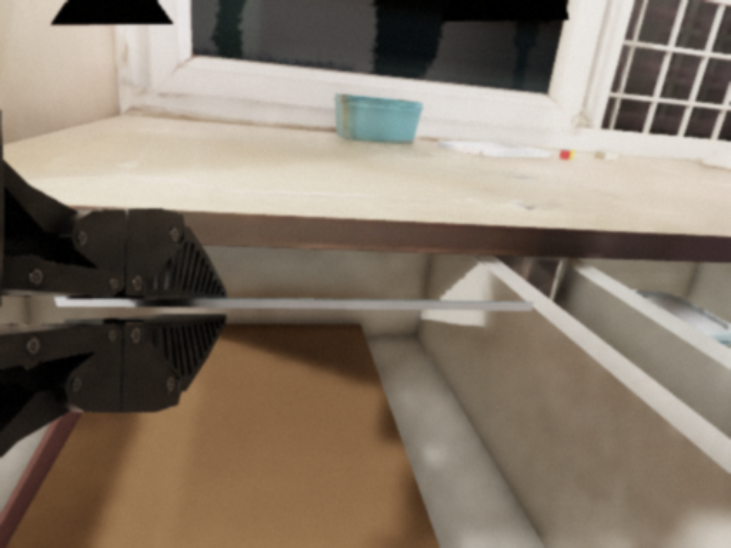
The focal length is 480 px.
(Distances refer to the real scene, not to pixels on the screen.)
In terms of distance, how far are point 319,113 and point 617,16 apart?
0.598m

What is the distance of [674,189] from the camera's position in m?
0.594

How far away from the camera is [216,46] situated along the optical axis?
2.572 ft

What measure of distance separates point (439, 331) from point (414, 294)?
2.06 inches

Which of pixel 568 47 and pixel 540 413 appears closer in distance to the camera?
pixel 540 413

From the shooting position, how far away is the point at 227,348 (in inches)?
15.57

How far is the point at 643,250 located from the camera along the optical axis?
36.1cm

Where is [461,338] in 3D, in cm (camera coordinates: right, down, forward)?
(7.6, 5.1, 37.8)

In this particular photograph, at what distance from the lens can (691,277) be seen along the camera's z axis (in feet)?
2.246

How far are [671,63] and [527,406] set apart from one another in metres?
1.291

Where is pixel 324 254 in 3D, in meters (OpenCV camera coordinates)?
(-0.036, -0.017, 0.431)

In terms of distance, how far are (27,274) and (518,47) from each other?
3.110 ft

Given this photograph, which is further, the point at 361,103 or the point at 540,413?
the point at 361,103

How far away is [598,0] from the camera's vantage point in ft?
2.779

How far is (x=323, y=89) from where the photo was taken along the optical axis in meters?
0.816

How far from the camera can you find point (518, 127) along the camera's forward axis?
2.983ft

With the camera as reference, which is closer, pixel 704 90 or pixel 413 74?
pixel 413 74

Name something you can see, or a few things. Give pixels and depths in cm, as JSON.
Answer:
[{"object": "empty light blue tub", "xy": [364, 127], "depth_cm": 74.2}, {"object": "white rectangular lid", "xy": [520, 149], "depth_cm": 86.2}]
